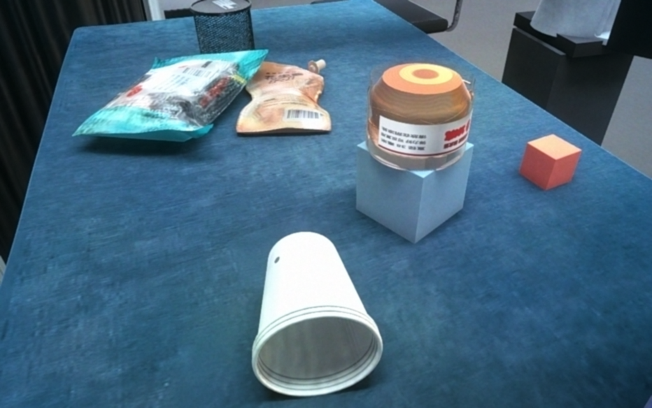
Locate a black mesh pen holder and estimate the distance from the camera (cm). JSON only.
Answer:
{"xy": [224, 6], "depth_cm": 67.1}

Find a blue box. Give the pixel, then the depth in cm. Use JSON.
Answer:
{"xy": [403, 190], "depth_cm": 39.1}

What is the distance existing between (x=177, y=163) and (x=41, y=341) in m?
0.231

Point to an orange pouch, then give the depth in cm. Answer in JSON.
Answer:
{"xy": [298, 92], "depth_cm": 62.4}

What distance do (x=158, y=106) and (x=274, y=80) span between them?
0.611 ft

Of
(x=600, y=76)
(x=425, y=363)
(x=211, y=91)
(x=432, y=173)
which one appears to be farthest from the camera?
(x=600, y=76)

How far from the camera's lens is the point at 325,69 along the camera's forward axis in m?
0.720

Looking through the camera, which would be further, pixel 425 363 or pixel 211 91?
pixel 211 91

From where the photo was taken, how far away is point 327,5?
998 millimetres

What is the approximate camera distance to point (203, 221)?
0.437 meters

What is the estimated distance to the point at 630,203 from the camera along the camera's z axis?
451mm

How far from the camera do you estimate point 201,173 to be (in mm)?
501

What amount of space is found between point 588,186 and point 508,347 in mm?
228

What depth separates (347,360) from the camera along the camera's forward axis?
309 mm

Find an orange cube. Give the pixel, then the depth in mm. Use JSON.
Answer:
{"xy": [539, 166], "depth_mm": 466}

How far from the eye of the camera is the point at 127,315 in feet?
1.154

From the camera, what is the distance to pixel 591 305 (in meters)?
0.353

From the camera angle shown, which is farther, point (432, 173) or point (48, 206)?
point (48, 206)

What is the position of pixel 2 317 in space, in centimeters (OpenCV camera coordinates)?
(-23.1, 8.1, 35.0)

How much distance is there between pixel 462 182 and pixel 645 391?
0.650ft

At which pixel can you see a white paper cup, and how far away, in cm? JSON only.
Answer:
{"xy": [293, 287], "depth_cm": 29.0}

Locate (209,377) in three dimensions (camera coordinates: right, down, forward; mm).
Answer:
(-74, 110, 310)
